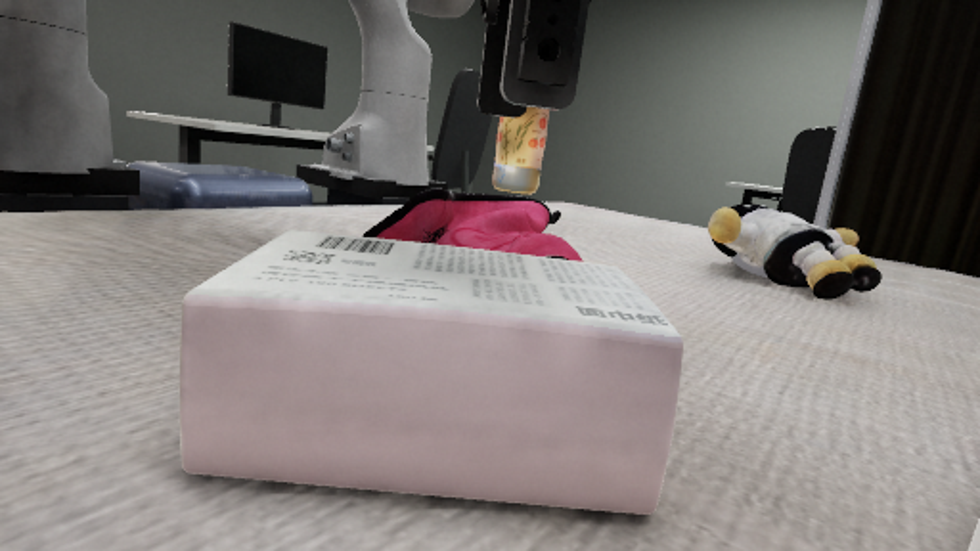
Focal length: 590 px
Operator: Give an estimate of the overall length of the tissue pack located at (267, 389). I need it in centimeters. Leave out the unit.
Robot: 13.4
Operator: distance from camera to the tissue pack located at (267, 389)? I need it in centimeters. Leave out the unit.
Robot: 15.7
